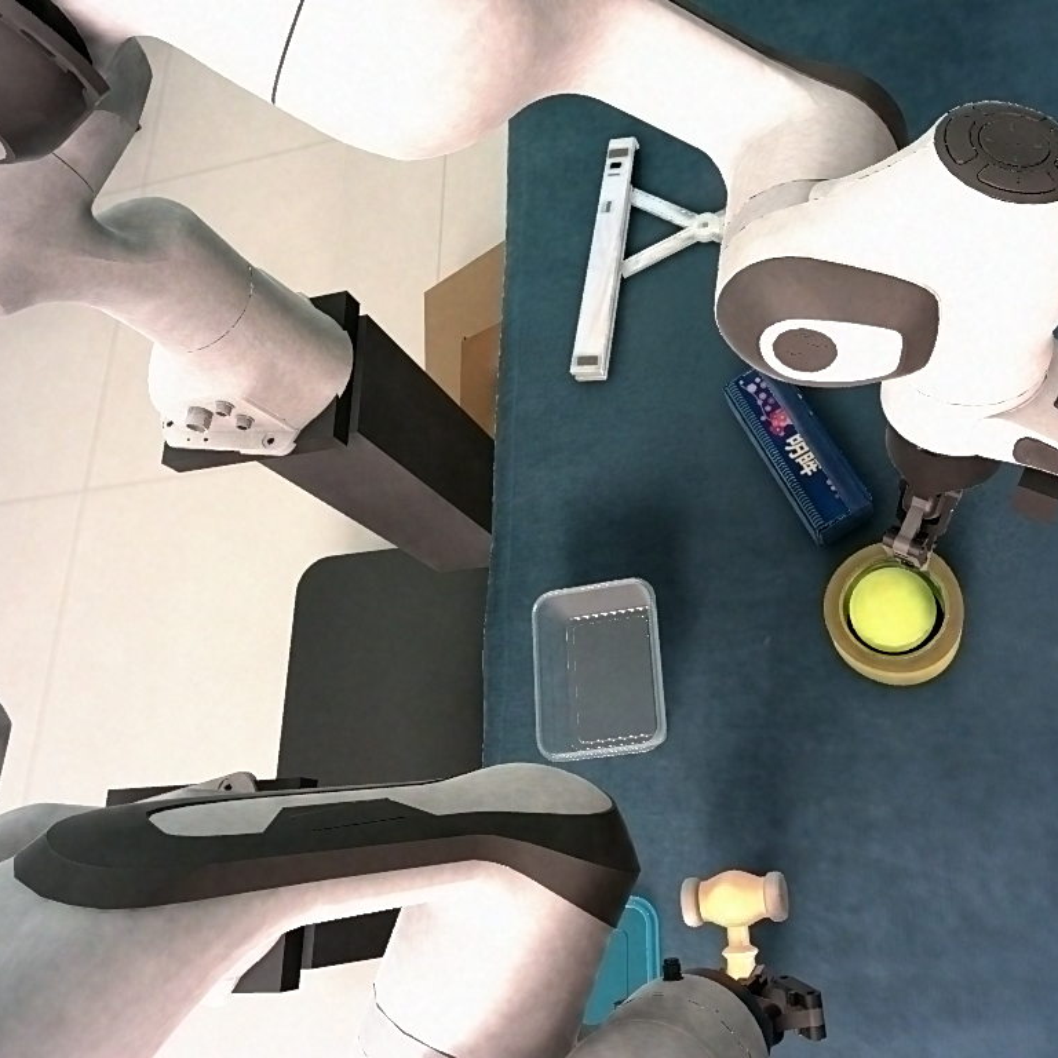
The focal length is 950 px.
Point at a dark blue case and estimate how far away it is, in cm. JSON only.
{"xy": [810, 464], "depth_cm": 78.5}
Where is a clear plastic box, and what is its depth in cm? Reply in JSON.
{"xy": [577, 678], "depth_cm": 81.2}
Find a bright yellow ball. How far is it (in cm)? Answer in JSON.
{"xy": [890, 606], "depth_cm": 70.1}
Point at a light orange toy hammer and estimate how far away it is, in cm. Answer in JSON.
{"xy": [733, 901], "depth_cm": 66.6}
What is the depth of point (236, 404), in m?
0.912
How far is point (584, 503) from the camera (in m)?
0.869
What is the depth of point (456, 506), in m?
1.174
